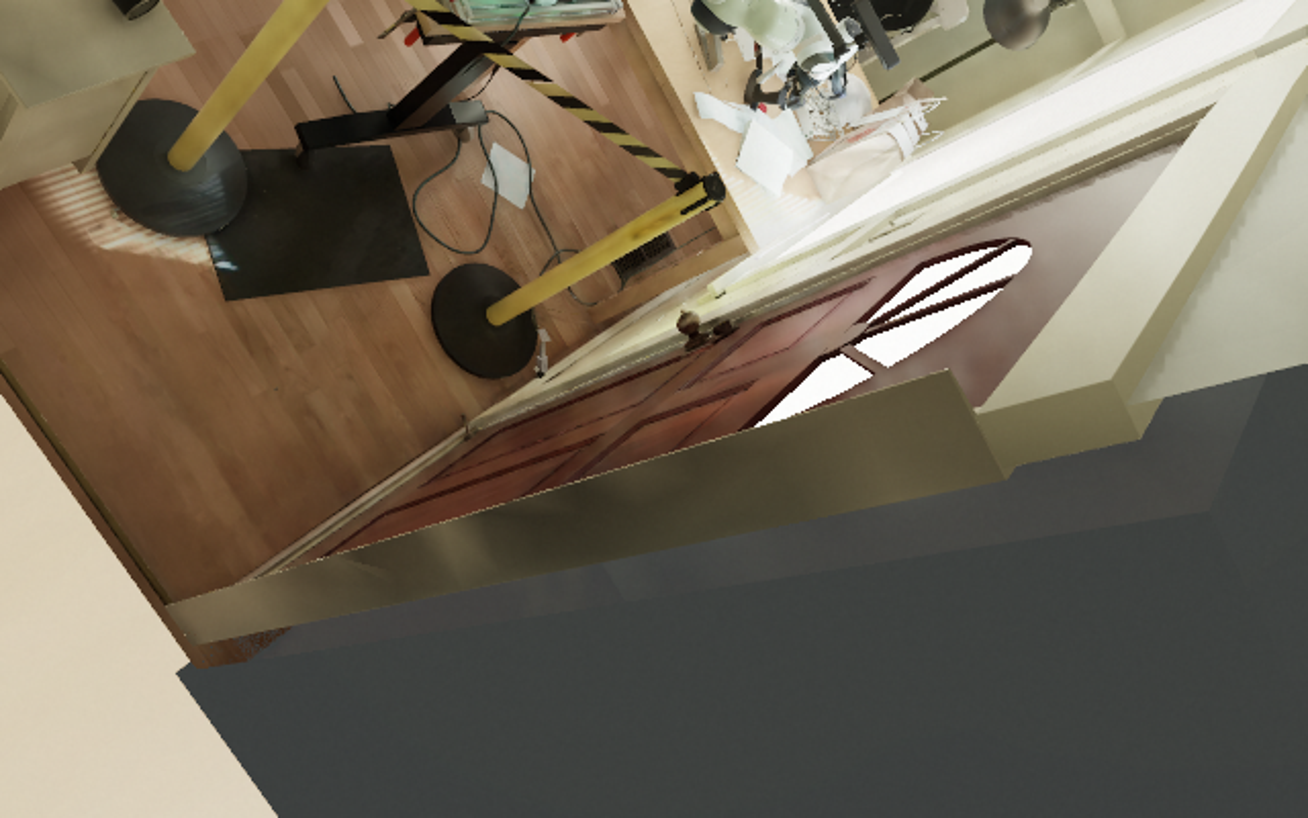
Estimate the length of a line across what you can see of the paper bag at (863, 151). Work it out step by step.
Actual size: about 37.3 cm
Edges: (815, 184), (926, 110)
Size in the image = sqrt((926 - 815)^2 + (184 - 110)^2) = 133 px
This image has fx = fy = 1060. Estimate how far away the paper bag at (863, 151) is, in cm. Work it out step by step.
Depth = focal length * actual size / size in the image = 1060 * 37.3 / 133 = 297.3 cm
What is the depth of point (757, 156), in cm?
292.9
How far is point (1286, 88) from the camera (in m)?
1.325
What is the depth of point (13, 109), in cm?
189.5
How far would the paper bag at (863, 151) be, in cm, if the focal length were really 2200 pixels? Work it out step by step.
Depth = focal length * actual size / size in the image = 2200 * 37.3 / 133 = 617.0 cm
